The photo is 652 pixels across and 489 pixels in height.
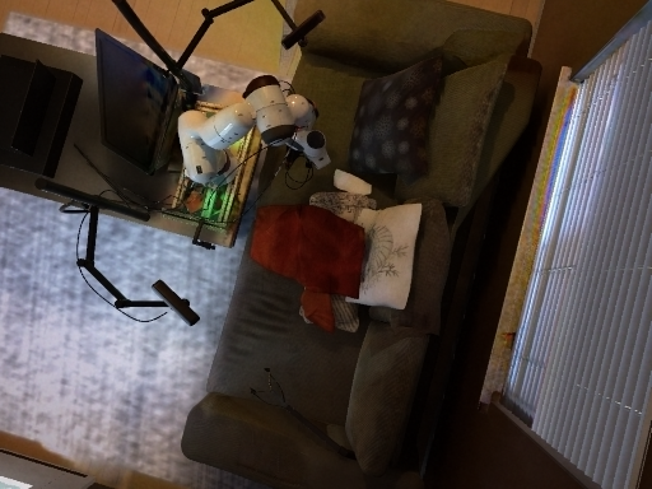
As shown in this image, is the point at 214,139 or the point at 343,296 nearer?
the point at 214,139

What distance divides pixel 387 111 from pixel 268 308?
3.365ft

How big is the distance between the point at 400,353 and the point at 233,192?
3.005 feet

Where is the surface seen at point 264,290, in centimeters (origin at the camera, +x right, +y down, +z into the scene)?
(-28.4, 21.4, 259.6)

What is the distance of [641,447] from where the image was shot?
1.05 meters

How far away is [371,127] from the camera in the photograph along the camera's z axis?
2.44 meters

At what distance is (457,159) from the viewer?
216.3 centimetres

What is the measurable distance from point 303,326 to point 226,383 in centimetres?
43.8

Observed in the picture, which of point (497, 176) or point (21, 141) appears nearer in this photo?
point (21, 141)

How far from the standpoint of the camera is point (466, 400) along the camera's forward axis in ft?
7.89

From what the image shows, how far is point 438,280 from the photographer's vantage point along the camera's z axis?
2.18 meters

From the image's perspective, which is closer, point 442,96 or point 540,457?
point 540,457

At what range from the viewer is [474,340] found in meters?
2.56

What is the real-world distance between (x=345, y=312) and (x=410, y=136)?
2.589 ft

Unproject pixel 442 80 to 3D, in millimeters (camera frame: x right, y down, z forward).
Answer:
(500, -703, 2426)

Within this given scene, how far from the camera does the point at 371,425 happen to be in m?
2.10

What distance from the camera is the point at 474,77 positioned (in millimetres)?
2222
